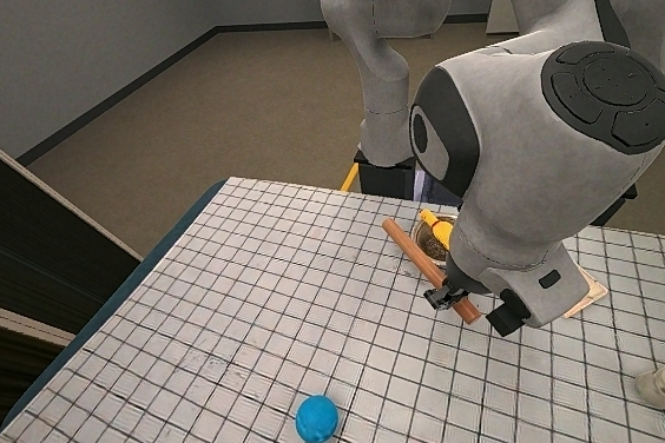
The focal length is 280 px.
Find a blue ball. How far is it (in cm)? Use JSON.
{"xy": [320, 425], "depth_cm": 38.2}
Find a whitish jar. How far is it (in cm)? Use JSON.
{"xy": [660, 399], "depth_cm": 38.0}
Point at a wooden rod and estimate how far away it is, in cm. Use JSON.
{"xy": [394, 232], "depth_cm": 51.4}
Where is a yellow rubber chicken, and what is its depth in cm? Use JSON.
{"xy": [443, 237], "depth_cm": 53.0}
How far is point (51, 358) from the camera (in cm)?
78.4
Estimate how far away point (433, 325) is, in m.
0.505
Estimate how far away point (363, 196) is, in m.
0.720
